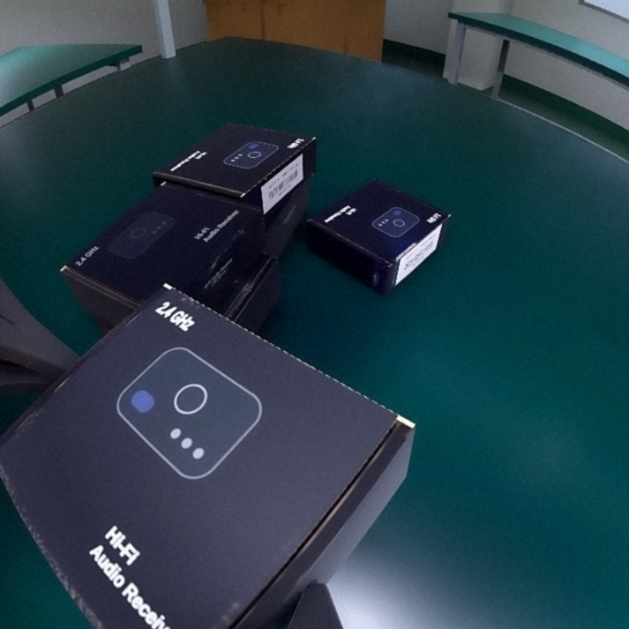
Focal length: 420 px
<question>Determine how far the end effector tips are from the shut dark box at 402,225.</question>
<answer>13.0 inches</answer>
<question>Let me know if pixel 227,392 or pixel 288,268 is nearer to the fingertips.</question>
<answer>pixel 227,392</answer>
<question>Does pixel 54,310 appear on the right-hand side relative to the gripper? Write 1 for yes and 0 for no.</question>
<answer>0</answer>
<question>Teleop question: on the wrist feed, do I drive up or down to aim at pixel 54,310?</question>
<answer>up</answer>
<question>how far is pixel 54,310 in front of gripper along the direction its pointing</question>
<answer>10.8 inches</answer>
